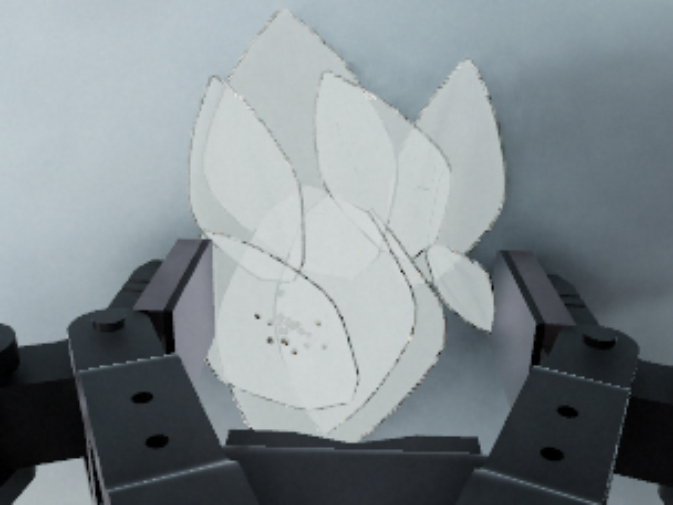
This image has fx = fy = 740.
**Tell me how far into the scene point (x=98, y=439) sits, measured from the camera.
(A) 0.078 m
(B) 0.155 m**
(A)

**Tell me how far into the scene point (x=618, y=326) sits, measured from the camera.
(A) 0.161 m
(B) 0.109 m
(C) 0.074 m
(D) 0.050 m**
(A)

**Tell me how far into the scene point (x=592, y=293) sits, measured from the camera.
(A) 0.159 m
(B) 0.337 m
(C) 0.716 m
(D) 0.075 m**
(A)

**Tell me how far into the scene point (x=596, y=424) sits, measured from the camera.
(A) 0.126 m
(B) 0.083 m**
(B)

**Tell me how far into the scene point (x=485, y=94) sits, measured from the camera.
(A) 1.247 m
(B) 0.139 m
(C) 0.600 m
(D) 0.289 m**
(B)

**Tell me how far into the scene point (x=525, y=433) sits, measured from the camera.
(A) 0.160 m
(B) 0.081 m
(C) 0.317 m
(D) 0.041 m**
(B)

